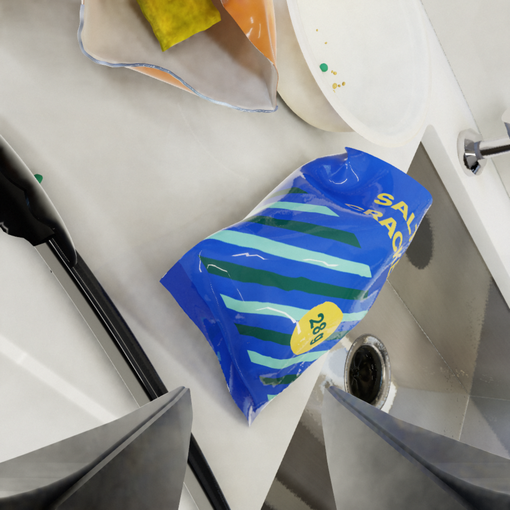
**From the fingertips, how far forward (along the gripper axis) is the blue packet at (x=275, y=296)?**
Around 9.1cm

**Right or left: which way to slide the gripper toward point (x=273, y=447)?**
Right

**Verify: TCP axis passes within 1cm of point (x=247, y=293). Write 1 for yes and 0 for no.**
0

**Check the distance from my fingertips to point (x=250, y=490).**
Around 16.6cm

